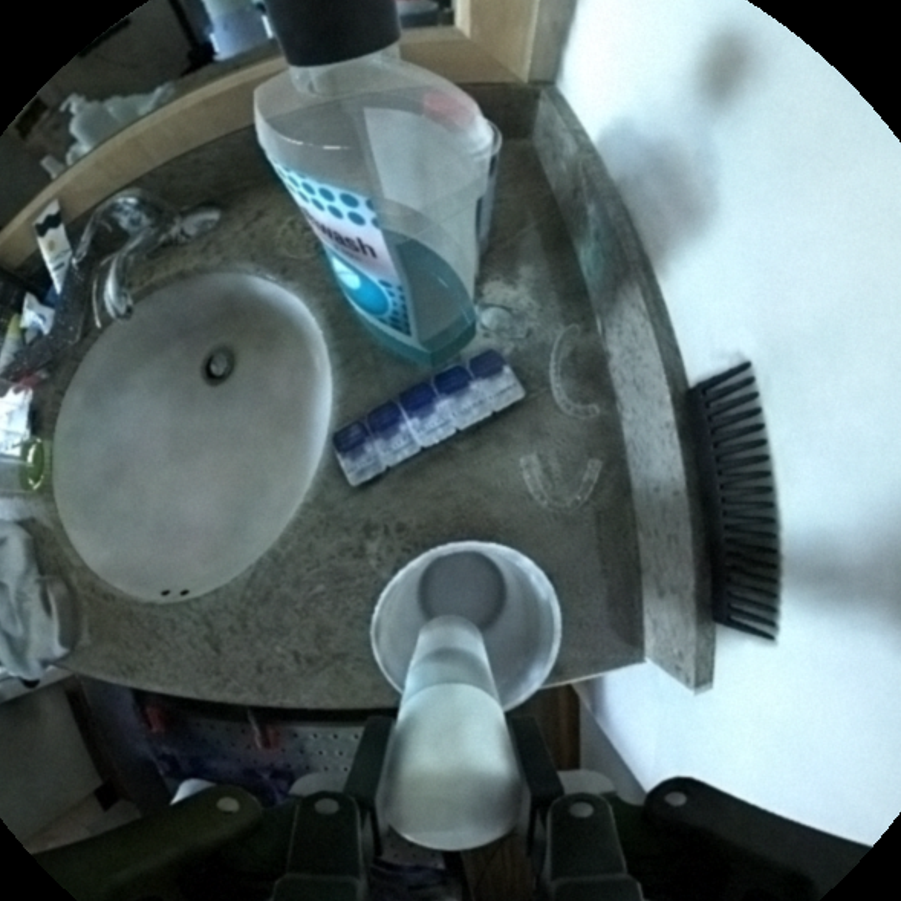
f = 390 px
How much should the end effector move right or left, up or down, and forward or back to get to the clear dental aligner seen at 566,407? Answer in centimeters. Number only. Count right and down and forward as positive.
(8.9, -14.6, 17.6)
